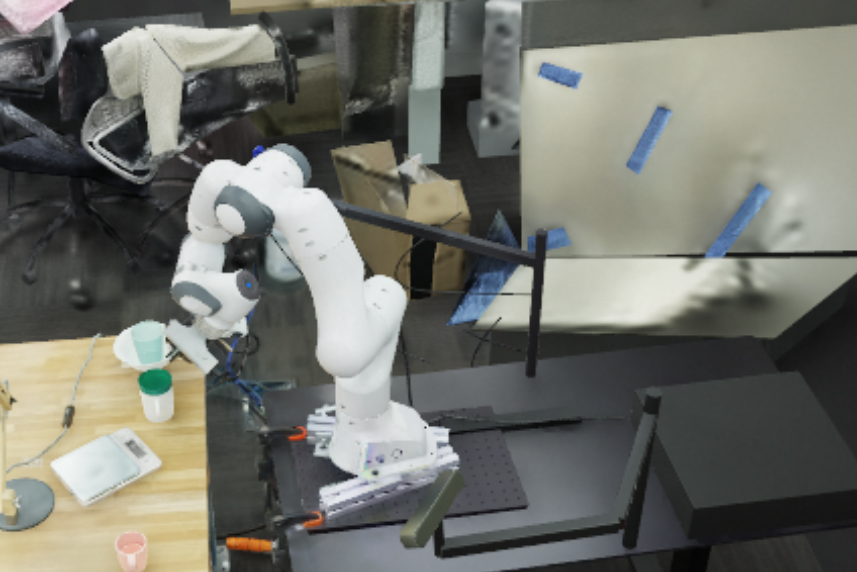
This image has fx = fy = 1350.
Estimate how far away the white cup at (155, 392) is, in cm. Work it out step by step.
Physical span: about 12.0 cm
Endpoints: (153, 368), (159, 422)
Span in pixels = sqrt((159 - 153)^2 + (422 - 368)^2) = 54 px
Distance = focal length * physical span / span in pixels = 1350 * 12.0 / 54 = 300.0 cm
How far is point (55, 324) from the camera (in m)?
4.485
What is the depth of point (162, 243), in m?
4.819
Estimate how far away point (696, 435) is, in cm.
274.8
